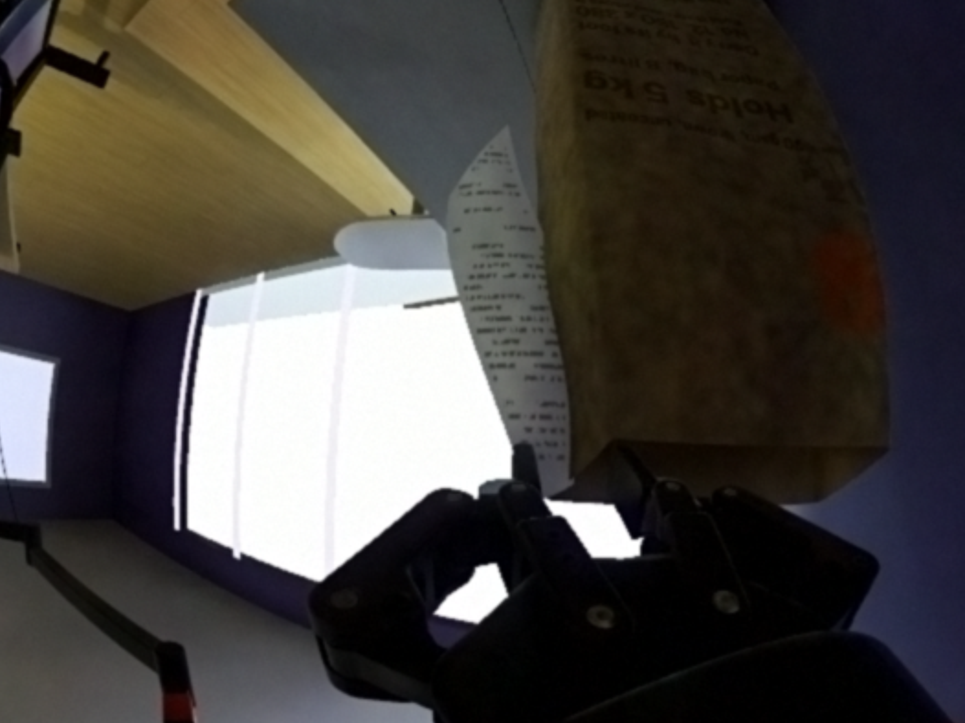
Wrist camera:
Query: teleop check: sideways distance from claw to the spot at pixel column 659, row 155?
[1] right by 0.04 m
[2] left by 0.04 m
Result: 1
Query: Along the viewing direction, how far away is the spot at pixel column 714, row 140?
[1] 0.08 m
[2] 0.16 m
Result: 2
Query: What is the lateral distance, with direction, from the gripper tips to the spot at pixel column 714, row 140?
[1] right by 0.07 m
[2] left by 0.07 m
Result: 1
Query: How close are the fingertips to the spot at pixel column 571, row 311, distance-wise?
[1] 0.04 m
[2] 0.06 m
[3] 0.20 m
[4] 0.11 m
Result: 2
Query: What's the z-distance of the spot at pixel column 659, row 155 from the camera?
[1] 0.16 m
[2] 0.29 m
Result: 1
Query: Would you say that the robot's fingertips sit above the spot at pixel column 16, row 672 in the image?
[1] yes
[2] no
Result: 1
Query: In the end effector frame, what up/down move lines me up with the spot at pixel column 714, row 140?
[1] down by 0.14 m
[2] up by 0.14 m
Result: 2
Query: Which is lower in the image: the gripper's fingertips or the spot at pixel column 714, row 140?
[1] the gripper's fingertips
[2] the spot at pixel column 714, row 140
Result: 1
